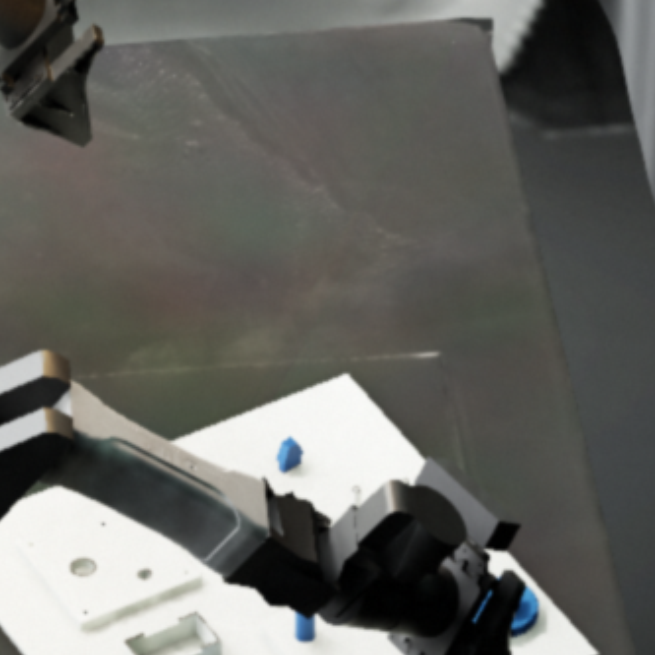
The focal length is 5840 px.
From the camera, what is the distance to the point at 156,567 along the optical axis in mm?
4598

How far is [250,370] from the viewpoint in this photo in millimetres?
4801

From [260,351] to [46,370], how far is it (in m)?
0.624

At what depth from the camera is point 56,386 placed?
4216 mm

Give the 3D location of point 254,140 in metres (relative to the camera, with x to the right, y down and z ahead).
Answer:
(-0.063, -0.161, 5.029)

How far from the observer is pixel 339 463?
4705 millimetres

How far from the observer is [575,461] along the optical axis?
15.476 feet

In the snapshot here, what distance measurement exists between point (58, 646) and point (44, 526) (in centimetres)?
13.9

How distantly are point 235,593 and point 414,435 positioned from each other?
0.790 ft

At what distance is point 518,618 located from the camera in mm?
4553

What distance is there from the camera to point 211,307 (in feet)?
15.949

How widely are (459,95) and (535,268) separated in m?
0.241

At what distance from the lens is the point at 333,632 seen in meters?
4.535

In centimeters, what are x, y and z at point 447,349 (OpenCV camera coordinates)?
(9.9, 1.8, 482.2)

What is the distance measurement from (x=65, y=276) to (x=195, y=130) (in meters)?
0.221

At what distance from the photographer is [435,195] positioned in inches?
195.79

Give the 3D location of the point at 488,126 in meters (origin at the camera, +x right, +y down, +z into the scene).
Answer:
(0.139, -0.173, 5.044)
